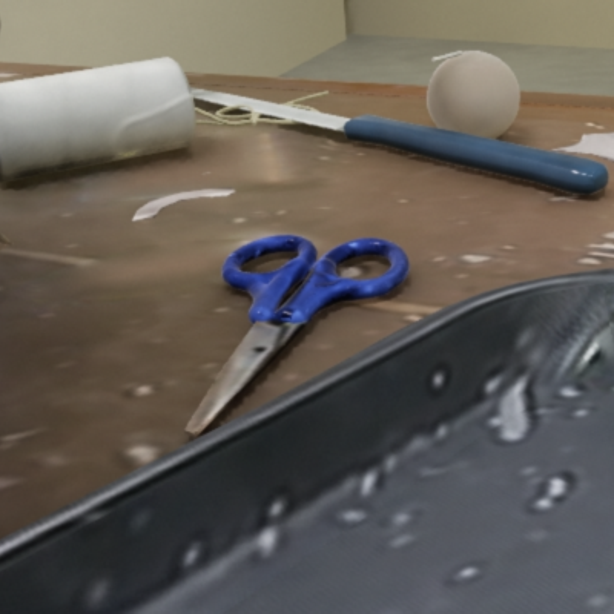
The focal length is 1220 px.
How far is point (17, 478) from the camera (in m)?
0.25
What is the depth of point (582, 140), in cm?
44.9
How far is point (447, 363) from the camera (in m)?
0.25
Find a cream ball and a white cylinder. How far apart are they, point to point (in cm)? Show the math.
Cream ball: pixel (488, 102), depth ~ 43.7 cm
White cylinder: pixel (34, 135), depth ~ 42.0 cm
Difference across the image ~ 15.7 cm
Depth difference = 43.7 - 42.0 = 1.7 cm
Straight-line distance = sqrt(difference across the image**2 + depth difference**2) = sqrt(15.7**2 + 1.7**2) = 15.8 cm
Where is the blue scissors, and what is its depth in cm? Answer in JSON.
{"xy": [266, 346], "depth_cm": 29.3}
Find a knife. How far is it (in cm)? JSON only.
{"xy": [487, 158], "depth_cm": 41.5}
